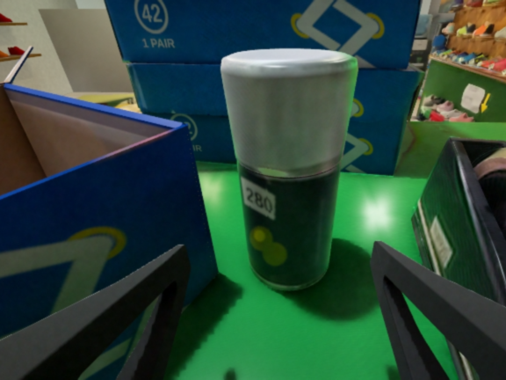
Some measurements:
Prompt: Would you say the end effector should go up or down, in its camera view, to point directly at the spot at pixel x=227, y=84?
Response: Up

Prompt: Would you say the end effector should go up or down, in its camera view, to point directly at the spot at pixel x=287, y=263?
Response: Down

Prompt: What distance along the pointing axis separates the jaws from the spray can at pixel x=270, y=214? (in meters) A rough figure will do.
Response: Roughly 0.04 metres

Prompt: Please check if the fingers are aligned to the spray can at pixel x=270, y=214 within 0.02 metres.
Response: Yes

